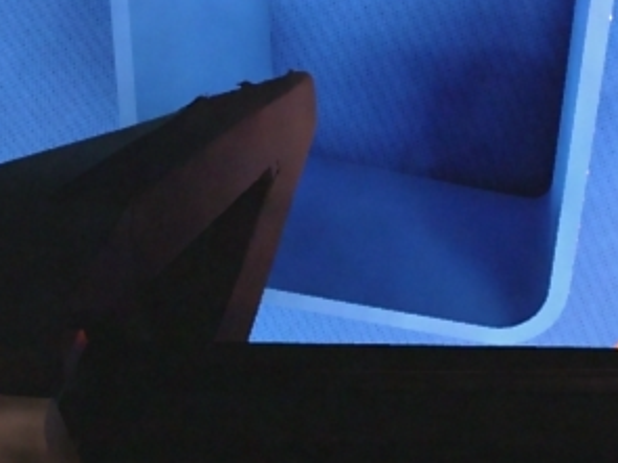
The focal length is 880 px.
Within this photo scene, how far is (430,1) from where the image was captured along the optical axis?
0.279 m

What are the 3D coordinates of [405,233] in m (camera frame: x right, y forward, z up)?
(0.031, 0.281, -0.001)

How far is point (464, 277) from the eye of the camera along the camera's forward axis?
0.260 metres

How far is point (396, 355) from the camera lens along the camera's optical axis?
0.296 ft

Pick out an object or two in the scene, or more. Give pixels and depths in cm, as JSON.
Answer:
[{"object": "blue bin", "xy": [440, 252], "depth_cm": 27.2}]

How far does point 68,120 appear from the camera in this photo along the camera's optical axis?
0.343 metres

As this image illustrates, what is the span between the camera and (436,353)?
0.090 metres

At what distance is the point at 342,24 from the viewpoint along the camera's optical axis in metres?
0.294

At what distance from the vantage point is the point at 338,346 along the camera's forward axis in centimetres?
9.2

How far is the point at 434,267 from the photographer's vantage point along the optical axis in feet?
0.870

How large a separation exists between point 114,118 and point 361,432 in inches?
10.63

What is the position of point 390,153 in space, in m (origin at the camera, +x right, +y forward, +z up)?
(0.029, 0.311, 0.027)

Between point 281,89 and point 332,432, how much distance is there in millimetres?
76
